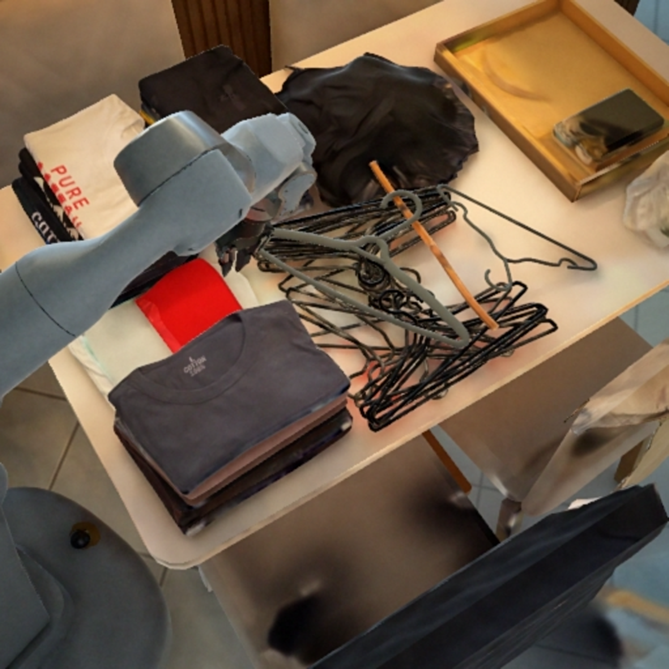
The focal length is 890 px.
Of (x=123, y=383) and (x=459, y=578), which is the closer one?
(x=459, y=578)

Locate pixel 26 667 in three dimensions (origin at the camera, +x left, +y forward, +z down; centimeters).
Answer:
(55.9, 162.2, 60.4)

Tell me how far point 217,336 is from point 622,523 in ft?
1.98

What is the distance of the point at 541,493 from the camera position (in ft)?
5.13

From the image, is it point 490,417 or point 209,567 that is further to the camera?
point 490,417

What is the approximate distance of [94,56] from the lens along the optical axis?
167.9 centimetres

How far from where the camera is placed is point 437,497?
5.307 feet

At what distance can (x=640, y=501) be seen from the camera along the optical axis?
1103 millimetres

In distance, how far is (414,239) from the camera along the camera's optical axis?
1520 millimetres

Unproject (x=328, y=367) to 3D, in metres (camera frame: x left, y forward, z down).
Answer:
(0.008, 1.264, 0.047)

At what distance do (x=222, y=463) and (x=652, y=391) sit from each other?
0.57 m

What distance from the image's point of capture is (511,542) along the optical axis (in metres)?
1.19

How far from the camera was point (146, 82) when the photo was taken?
1.54 metres

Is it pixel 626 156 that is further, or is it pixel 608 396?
pixel 626 156

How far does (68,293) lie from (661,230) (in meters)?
1.10

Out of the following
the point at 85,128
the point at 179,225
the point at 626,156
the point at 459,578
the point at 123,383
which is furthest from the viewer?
the point at 626,156

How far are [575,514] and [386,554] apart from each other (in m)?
0.48

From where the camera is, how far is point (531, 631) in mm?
1154

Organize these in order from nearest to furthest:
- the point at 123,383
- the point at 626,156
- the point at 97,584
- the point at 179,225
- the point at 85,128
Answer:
the point at 179,225 → the point at 123,383 → the point at 85,128 → the point at 626,156 → the point at 97,584

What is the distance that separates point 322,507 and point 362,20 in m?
1.09

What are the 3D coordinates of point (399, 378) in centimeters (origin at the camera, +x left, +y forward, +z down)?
(-9.8, 135.1, 6.6)

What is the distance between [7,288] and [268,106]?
2.682 ft

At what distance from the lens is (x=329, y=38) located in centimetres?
198.7
